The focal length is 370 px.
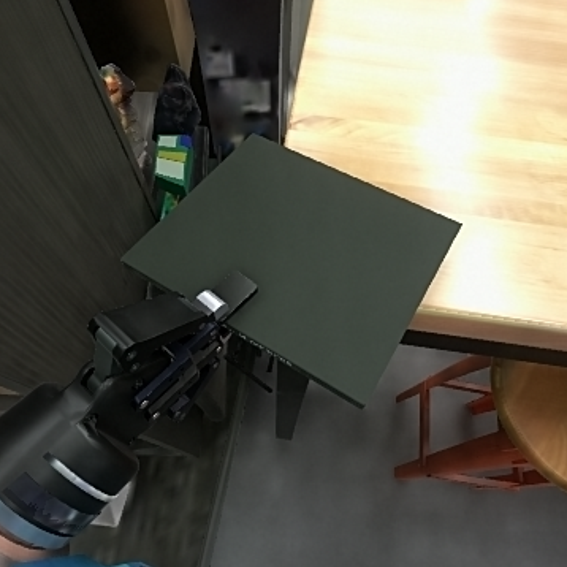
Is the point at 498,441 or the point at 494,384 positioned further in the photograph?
the point at 498,441

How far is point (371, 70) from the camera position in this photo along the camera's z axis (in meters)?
0.423

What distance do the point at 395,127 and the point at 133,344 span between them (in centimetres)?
32.6

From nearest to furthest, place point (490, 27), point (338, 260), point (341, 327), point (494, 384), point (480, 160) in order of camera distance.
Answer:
point (341, 327) < point (338, 260) < point (480, 160) < point (490, 27) < point (494, 384)

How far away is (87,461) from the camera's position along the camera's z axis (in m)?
0.175

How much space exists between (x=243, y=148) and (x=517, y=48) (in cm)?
35.7

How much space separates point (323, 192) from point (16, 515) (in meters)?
0.280

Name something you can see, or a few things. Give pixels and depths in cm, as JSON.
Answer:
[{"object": "thin dark book", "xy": [357, 298], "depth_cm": 25.6}]

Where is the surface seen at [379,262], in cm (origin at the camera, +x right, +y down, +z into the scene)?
(7.1, -1.1, 27.3)

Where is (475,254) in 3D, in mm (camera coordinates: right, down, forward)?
(158, -19, 304)

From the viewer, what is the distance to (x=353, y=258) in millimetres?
275

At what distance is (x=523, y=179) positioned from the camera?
34.7 cm

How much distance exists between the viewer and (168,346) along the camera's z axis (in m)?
0.221

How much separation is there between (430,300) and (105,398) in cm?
22.9

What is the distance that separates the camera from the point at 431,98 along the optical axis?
15.82 inches

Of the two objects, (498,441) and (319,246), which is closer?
(319,246)

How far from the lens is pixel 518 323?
0.276 metres

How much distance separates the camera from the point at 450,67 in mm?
430
